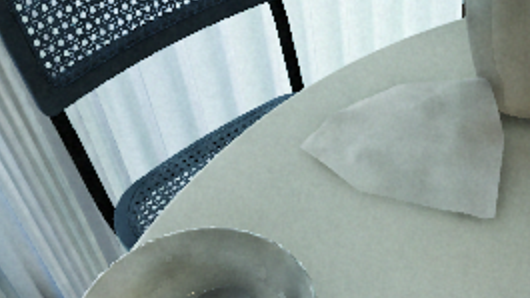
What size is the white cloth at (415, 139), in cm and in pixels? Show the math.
Physical size ~ 17.2 cm
Edge pixels: (320, 127), (501, 150)
Size in pixels = sqrt((501 - 320)**2 + (150 - 127)**2) = 182 px
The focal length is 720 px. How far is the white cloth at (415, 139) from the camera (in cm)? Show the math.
Distance = focal length * physical size / size in pixels = 720 * 17.2 / 182 = 68.0 cm
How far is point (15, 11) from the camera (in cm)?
92.5
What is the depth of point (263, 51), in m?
1.57
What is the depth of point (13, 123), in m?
1.19
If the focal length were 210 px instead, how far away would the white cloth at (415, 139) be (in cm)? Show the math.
Distance = focal length * physical size / size in pixels = 210 * 17.2 / 182 = 19.8 cm
